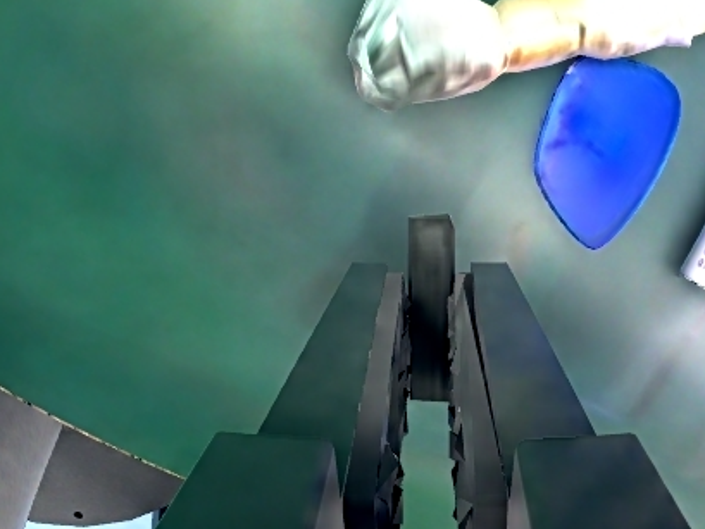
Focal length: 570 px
estimated depth of the blue plastic pick at [602, 155] (millimetres): 106
the point at [330, 266] vs the point at [135, 460] closest: point at [330, 266]
est. distance the blue plastic pick at [602, 155] to the point at [330, 266] (millimetres): 59
estimated depth of the point at [69, 402] (millimetres): 107
Distance (the point at [600, 40], the point at [569, 157]) (millimetres): 24
the point at [116, 114] depth (millimetres): 89
depth of the point at [600, 40] (millimetres): 90
the point at [366, 88] camera depth (millimetres): 86
